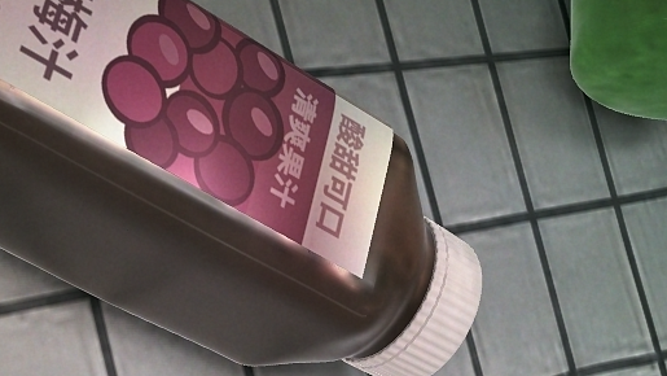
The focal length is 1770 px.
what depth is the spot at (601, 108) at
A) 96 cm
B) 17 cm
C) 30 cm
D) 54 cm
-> D
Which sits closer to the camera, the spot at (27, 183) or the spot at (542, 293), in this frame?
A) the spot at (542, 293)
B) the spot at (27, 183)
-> B
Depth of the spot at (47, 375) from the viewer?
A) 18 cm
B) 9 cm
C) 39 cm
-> C
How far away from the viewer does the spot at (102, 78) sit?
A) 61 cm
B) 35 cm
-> B
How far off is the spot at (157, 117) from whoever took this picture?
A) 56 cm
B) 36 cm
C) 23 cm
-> B
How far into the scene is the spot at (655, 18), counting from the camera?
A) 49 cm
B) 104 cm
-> A
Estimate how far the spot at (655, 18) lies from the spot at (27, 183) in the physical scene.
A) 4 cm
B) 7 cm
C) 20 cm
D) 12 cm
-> C
